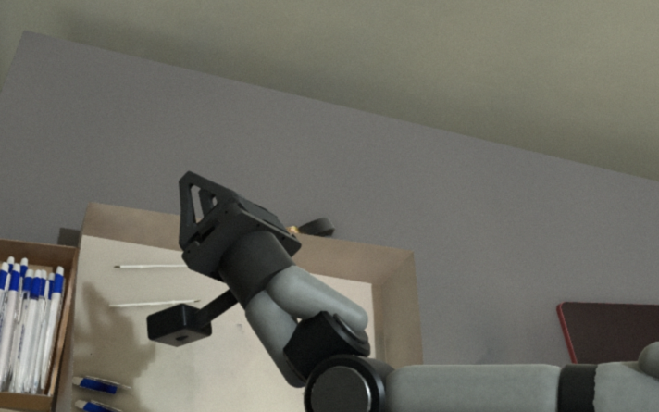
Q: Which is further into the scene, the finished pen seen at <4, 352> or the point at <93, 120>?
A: the point at <93, 120>
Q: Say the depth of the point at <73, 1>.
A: 117.4 cm
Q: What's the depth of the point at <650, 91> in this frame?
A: 133.0 cm
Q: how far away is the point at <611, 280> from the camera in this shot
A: 119.0 cm
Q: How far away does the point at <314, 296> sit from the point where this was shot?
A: 65.0 cm
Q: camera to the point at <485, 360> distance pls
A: 105.4 cm
